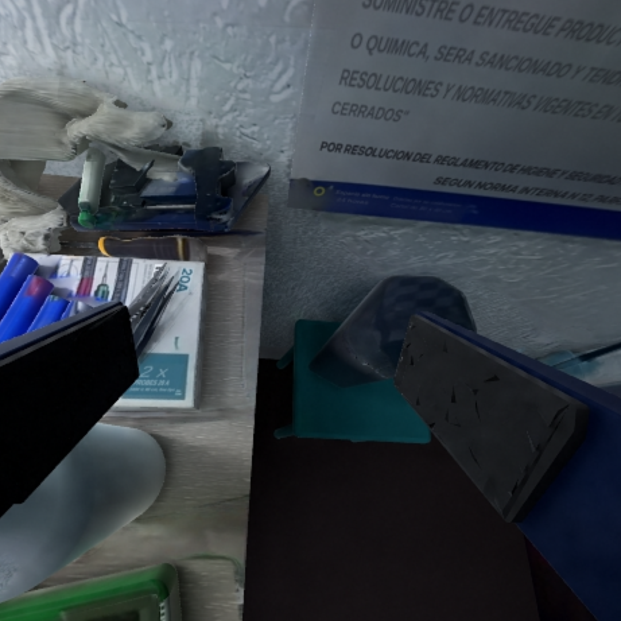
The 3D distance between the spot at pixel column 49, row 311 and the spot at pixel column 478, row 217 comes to 0.484 m.
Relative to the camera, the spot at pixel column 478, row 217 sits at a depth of 0.424 m.
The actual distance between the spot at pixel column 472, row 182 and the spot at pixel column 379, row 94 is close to 0.155 m.
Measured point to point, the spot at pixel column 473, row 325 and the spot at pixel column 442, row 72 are 0.291 m apart.
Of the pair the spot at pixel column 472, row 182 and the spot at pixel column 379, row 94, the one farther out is the spot at pixel column 472, row 182.
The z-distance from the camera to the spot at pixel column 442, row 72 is 0.279 m.
